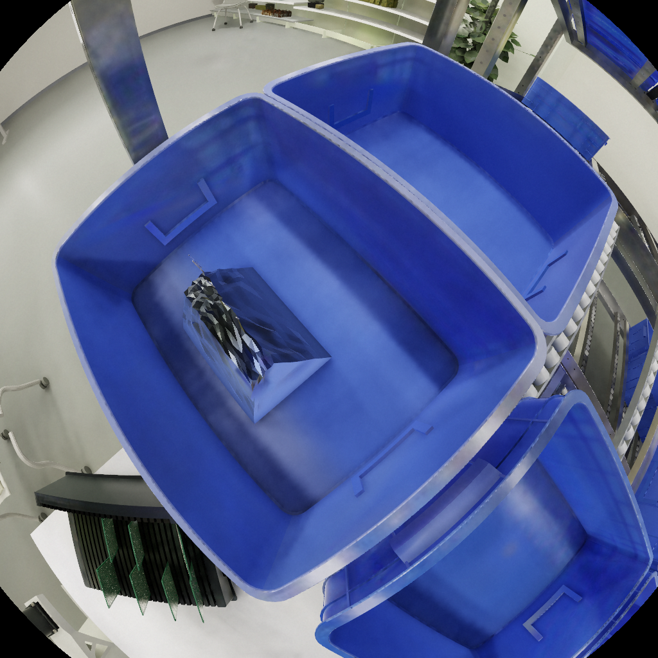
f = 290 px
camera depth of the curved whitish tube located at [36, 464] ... 0.567 meters.
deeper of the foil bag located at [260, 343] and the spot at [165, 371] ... The spot at [165, 371].
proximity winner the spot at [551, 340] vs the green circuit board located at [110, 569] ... The green circuit board located at [110, 569].
